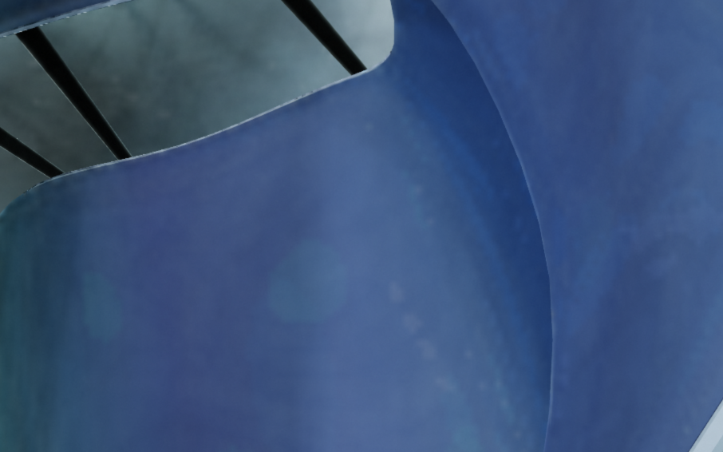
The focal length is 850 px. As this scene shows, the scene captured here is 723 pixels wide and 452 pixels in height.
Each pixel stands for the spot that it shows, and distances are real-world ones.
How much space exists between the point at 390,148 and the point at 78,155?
813mm

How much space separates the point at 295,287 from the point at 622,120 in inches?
13.84

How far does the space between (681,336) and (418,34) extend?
400mm

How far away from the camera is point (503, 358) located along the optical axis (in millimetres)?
526

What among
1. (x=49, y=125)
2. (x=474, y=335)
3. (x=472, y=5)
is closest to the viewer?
(x=472, y=5)

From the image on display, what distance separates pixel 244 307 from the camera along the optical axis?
1.941ft

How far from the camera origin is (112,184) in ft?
2.167

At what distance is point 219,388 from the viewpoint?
1.876 feet

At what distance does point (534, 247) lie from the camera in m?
0.507

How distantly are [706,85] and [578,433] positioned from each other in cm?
11.7

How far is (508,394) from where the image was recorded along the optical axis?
1.703 ft

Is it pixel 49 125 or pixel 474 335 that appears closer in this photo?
pixel 474 335

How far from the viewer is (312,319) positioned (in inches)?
22.79

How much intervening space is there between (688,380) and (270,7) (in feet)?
3.744

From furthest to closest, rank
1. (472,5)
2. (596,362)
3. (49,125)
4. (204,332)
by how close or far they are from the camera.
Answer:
(49,125)
(204,332)
(472,5)
(596,362)

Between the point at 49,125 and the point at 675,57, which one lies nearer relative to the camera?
the point at 675,57

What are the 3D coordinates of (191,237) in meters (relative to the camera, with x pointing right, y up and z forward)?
(-0.125, -0.008, 0.622)

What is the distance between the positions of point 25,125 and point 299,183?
34.61 inches

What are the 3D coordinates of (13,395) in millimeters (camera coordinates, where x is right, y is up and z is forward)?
(-251, -122, 614)

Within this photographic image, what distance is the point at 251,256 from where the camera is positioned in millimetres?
606

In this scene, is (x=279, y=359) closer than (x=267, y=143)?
Yes

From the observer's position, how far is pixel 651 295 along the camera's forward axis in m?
0.235

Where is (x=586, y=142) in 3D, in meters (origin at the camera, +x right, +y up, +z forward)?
(0.080, 0.030, 0.301)
